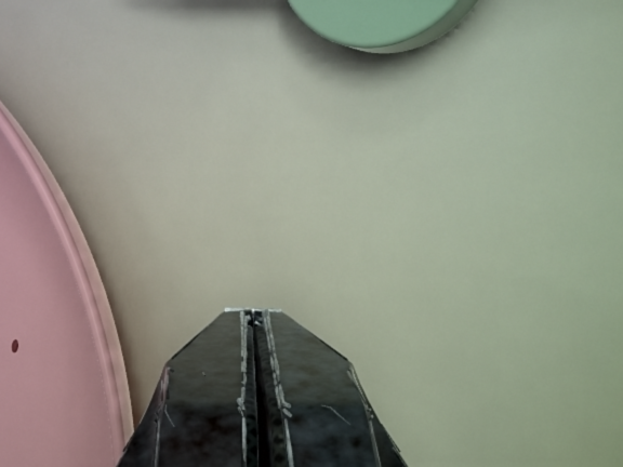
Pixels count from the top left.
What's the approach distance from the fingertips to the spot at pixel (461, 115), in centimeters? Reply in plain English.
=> To be level with the spot at pixel (461, 115), the gripper must still advance 3.8 centimeters.
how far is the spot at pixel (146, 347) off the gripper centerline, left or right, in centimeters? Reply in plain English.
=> The off-center distance of the spot at pixel (146, 347) from the gripper centerline is 1.9 centimeters to the left.
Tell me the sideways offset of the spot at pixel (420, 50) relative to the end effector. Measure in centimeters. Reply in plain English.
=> With respect to the gripper tips, the lateral displacement of the spot at pixel (420, 50) is 2.8 centimeters to the right.
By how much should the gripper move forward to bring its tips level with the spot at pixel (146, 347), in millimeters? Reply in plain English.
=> Moving straight along its axis, the tool tip reaches the level of the spot at pixel (146, 347) after 45 millimeters.
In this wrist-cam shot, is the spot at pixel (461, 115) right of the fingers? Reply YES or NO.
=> YES
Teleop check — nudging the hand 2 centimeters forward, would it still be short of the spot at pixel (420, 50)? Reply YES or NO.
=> YES
